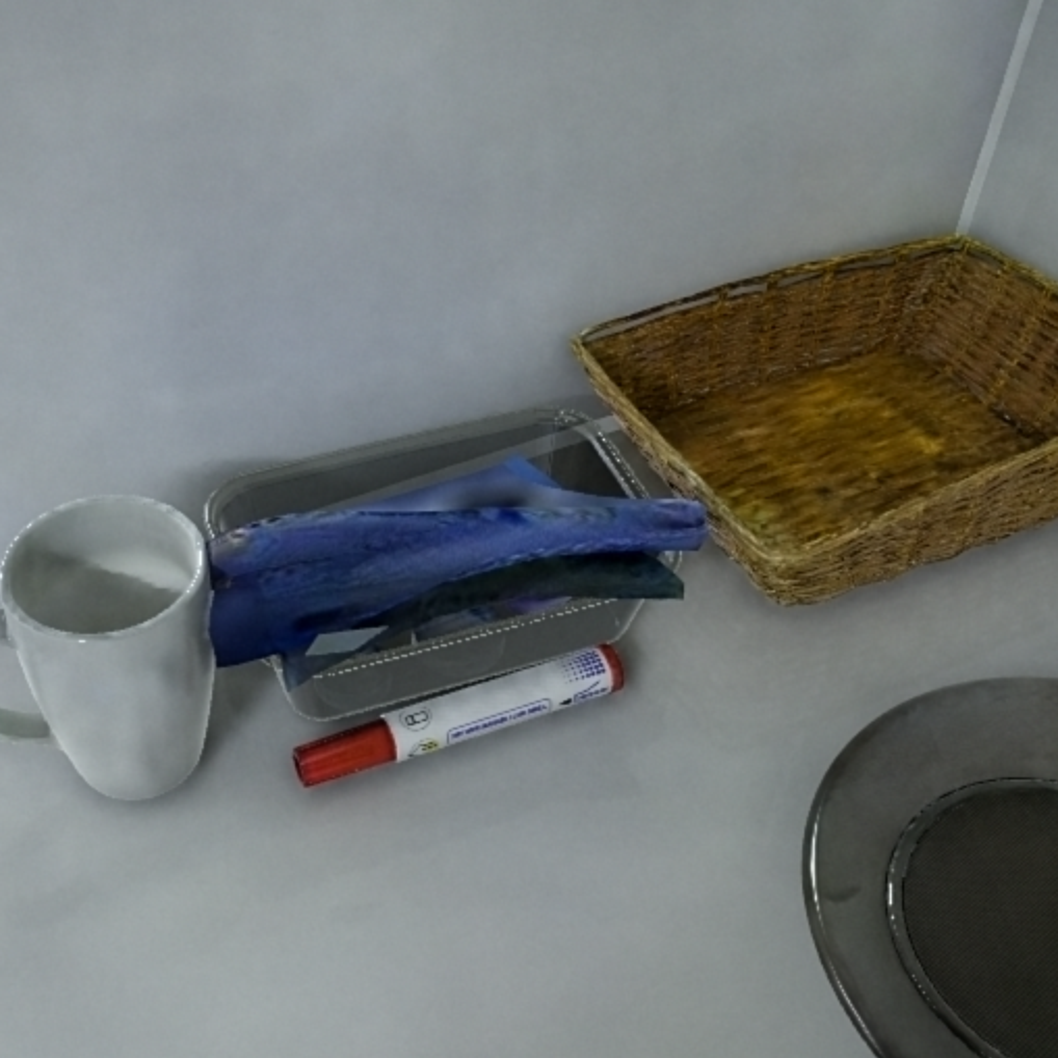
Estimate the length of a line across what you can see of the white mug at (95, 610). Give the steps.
True size ≈ 10.0 cm
Opposite edges: (34, 743), (148, 499)
Apparent size = √((148 − 34)² + (743 − 499)²) = 269 px
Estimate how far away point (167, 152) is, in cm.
49.9
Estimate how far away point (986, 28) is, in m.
0.645
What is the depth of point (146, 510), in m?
0.506
